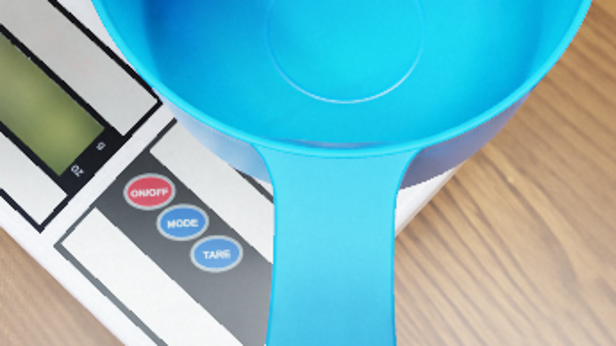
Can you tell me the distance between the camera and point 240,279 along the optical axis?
0.282 metres

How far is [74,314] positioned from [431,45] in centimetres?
16.0

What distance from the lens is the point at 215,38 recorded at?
0.200 meters

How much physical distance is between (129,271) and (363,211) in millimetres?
161

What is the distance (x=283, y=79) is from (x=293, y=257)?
6.6 cm

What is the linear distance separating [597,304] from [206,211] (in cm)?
12.9

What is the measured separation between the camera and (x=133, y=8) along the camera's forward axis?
0.180 meters

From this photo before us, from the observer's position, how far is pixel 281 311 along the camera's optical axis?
13.8 centimetres

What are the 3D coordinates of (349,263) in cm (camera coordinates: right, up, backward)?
(0.6, -1.3, -13.9)

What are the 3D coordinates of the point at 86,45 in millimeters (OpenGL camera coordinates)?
(-69, 40, -303)

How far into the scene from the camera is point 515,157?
0.311 m

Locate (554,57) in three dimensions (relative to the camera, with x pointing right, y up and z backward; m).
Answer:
(0.039, 0.018, -0.146)

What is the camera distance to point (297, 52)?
0.654 feet

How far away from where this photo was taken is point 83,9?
0.306 meters

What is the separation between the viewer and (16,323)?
301 millimetres

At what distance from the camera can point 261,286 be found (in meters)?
0.281
